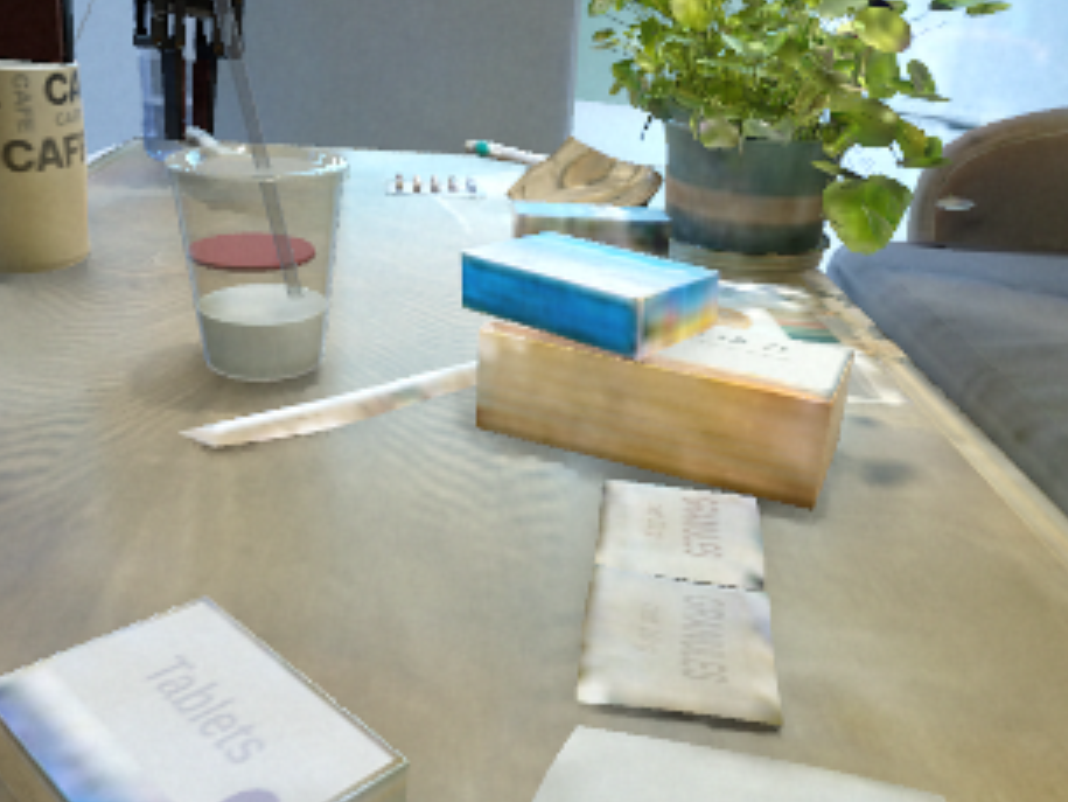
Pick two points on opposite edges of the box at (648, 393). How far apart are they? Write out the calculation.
Physical size: about 16.6 cm
Opposite edges: (476, 359), (839, 432)
Apparent size = sqrt((839 - 476)^2 + (432 - 359)^2) = 370 px
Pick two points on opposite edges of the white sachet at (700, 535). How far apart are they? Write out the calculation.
Physical size: about 6.5 cm
Opposite edges: (599, 521), (763, 544)
Apparent size = sqrt((763 - 599)^2 + (544 - 521)^2) = 166 px
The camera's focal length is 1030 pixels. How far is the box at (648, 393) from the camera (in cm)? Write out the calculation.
Distance = focal length * physical size / apparent size = 1030 * 16.6 / 370 = 46.2 cm
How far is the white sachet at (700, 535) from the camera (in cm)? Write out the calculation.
Distance = focal length * physical size / apparent size = 1030 * 6.5 / 166 = 40.3 cm
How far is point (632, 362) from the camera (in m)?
0.453
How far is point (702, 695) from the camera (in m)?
0.320
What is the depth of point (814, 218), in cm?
77.1
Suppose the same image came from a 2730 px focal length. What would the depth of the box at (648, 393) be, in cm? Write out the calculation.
Distance = focal length * physical size / apparent size = 2730 * 16.6 / 370 = 122.5 cm
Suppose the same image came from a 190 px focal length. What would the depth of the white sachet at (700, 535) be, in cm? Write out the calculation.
Distance = focal length * physical size / apparent size = 190 * 6.5 / 166 = 7.4 cm
